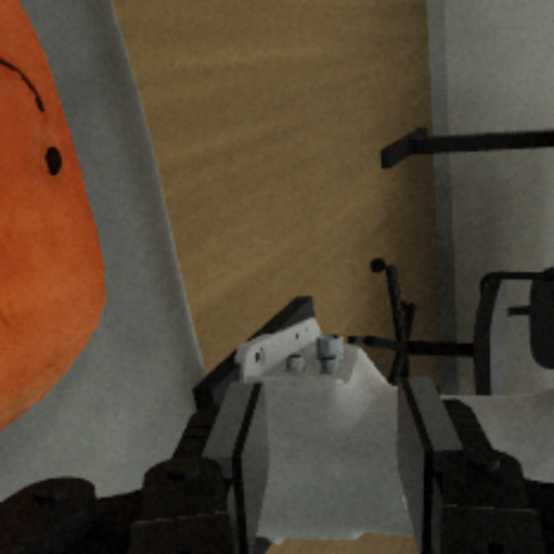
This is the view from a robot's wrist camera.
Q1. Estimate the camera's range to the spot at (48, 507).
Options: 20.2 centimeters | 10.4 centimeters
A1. 10.4 centimeters

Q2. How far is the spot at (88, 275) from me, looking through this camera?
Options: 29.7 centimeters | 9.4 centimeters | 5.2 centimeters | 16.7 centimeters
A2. 29.7 centimeters

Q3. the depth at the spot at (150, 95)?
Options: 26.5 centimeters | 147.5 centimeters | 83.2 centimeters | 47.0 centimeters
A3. 147.5 centimeters

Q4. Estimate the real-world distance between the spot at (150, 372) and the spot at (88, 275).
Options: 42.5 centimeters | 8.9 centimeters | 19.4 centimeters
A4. 19.4 centimeters

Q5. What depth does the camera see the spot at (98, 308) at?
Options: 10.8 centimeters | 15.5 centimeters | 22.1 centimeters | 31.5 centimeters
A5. 31.5 centimeters

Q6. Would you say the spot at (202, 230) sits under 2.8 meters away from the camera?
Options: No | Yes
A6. Yes

